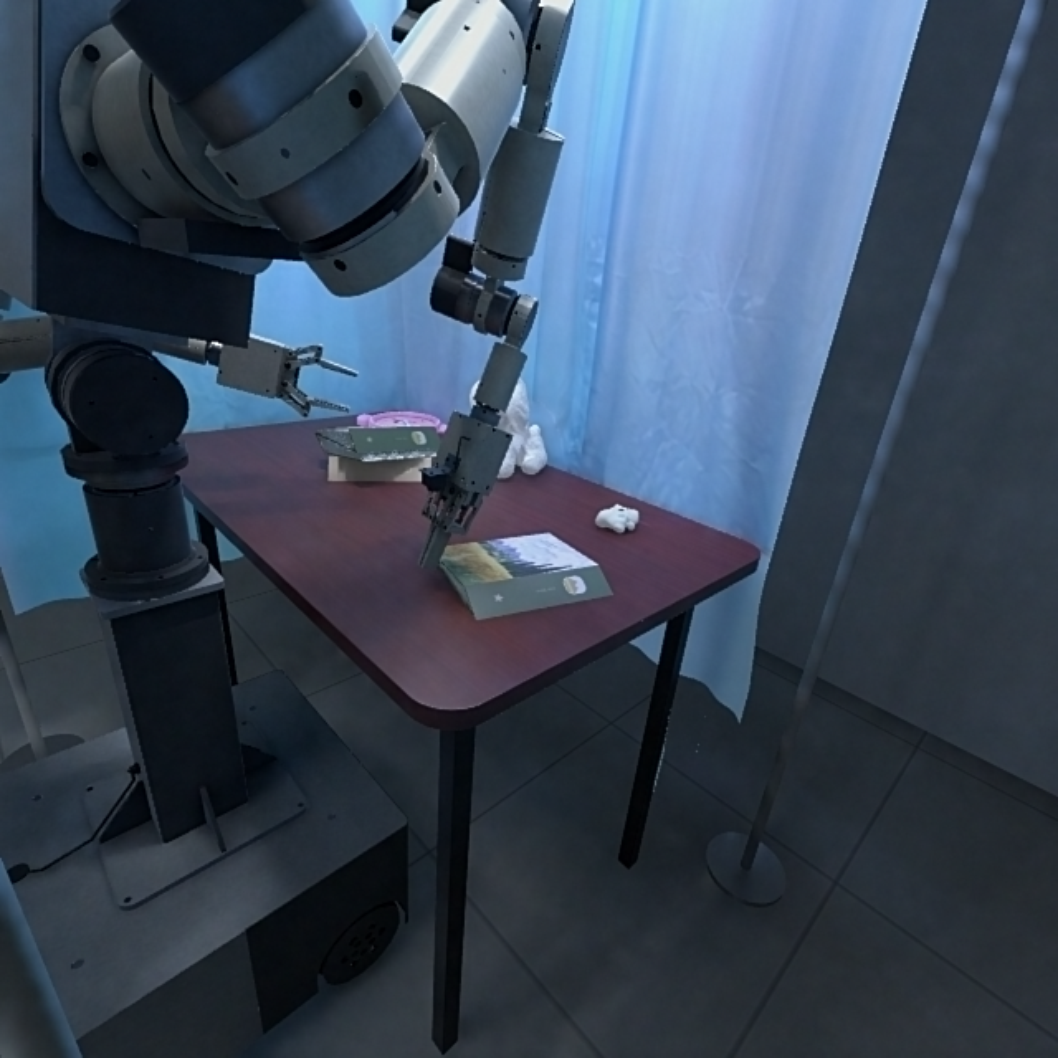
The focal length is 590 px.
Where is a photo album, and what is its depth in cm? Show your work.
Location: (485, 564)
Opposite edges: (451, 585), (590, 559)
Size in the image = √((590 − 451)² + (585 − 559)²) = 141 px
Real size ≈ 18.9 cm
Distance = focal length × real size / size in the image = 590 × 18.9 / 141 = 79.1 cm
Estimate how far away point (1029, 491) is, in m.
1.39
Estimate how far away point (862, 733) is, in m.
1.65
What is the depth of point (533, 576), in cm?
73.3
